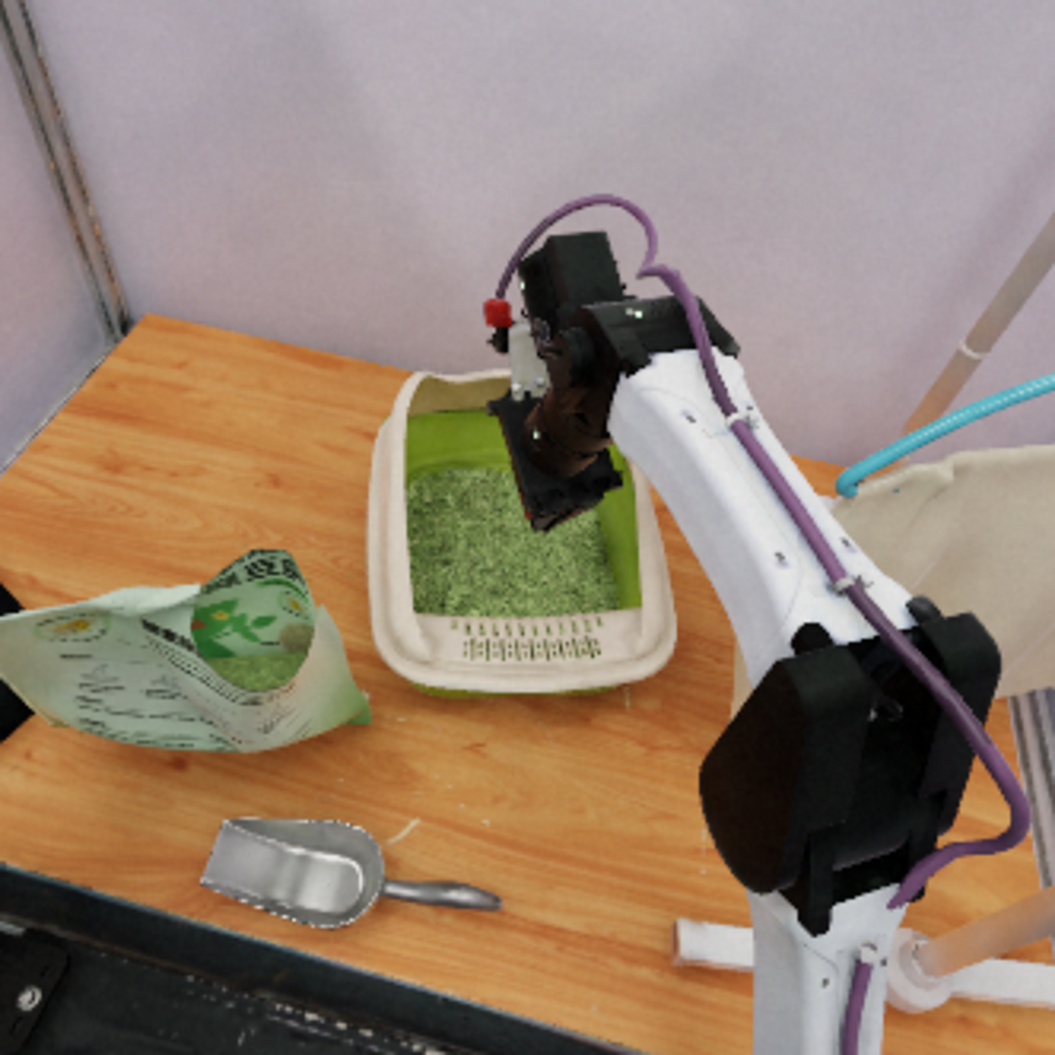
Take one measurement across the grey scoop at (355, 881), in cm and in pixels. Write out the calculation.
True size ≈ 7.2 cm
Edge pixels: (340, 927), (370, 836)
Size in pixels = √((370 - 340)² + (927 - 836)²) = 96 px
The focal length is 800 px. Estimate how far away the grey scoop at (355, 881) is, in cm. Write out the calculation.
Depth = focal length · true size / size in pixels = 800 · 7.2 / 96 = 60.0 cm
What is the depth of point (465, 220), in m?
0.889
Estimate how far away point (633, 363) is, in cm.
40.2
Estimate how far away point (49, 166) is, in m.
0.930
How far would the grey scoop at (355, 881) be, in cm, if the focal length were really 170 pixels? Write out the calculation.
Depth = focal length · true size / size in pixels = 170 · 7.2 / 96 = 12.8 cm
